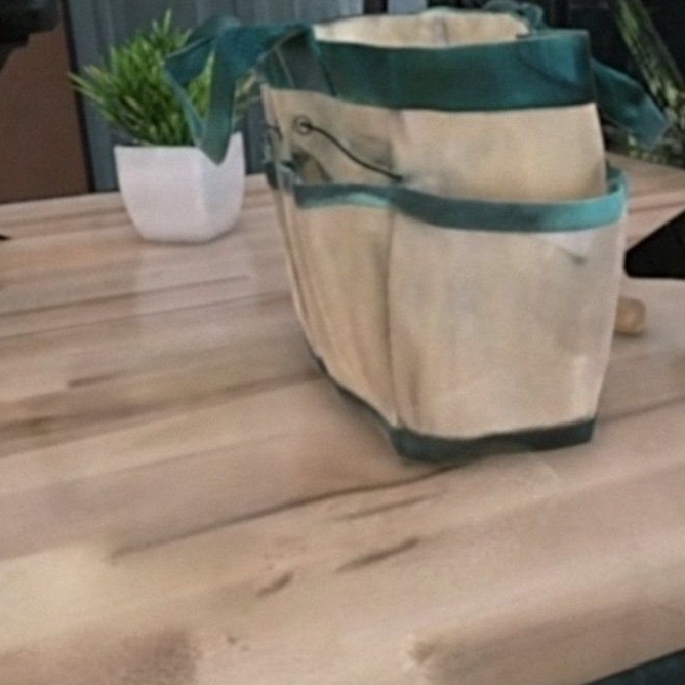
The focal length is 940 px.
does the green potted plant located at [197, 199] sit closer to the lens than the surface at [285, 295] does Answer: No.
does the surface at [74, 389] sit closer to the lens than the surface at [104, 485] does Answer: No.
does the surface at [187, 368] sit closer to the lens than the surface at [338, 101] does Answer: No.
